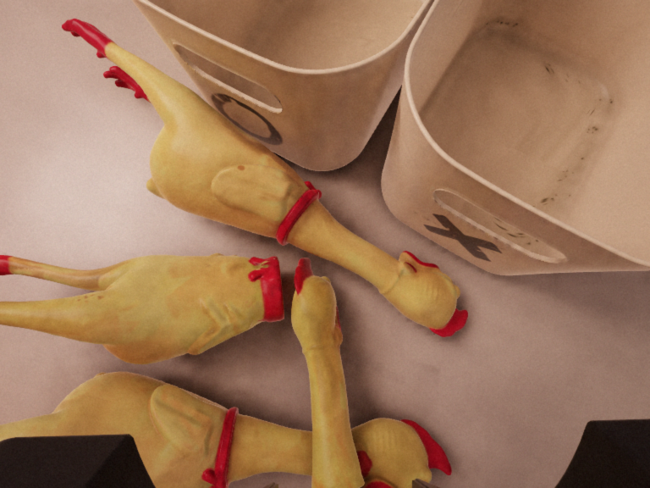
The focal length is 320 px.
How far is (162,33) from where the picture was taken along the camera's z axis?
0.596 ft

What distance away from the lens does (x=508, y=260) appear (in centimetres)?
21.5

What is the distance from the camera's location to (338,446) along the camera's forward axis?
0.197 m

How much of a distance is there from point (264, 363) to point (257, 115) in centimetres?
19.3

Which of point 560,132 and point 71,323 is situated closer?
point 71,323

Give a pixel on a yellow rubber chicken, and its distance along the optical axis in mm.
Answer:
(184, 290), 213 mm

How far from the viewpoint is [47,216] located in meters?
0.290

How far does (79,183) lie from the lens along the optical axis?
0.296 m

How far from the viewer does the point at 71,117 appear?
308mm

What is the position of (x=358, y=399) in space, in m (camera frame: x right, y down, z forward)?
(0.027, 0.126, 0.260)

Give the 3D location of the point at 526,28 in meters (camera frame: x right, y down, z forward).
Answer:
(0.190, -0.204, 0.302)

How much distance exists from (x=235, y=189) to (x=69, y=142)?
215 mm

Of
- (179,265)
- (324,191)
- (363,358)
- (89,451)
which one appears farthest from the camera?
(324,191)

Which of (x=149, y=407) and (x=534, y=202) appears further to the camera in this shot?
(x=534, y=202)

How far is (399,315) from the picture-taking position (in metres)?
0.271

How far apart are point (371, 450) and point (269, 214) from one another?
0.177m

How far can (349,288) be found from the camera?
0.905 ft

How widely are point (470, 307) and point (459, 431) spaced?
9.8 centimetres
